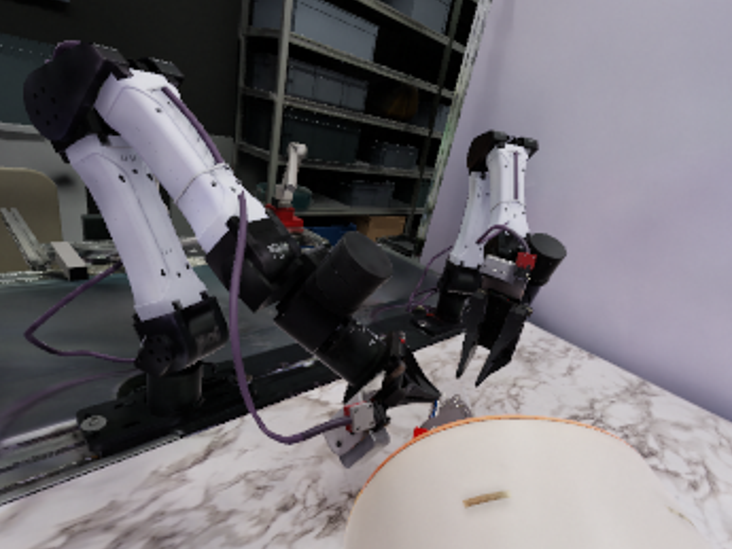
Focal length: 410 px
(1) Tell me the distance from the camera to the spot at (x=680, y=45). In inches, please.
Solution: The spot at (x=680, y=45) sits 33.1 inches from the camera.
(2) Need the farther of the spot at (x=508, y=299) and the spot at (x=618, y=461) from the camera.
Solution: Between the spot at (x=508, y=299) and the spot at (x=618, y=461), the one lying at greater depth is the spot at (x=508, y=299).
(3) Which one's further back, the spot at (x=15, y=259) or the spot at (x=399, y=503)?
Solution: Looking at the spot at (x=15, y=259) and the spot at (x=399, y=503), the one further back is the spot at (x=15, y=259).
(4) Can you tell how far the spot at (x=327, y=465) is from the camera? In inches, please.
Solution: The spot at (x=327, y=465) appears at a camera distance of 20.0 inches.
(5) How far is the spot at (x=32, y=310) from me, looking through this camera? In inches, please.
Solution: The distance from the camera to the spot at (x=32, y=310) is 28.7 inches.
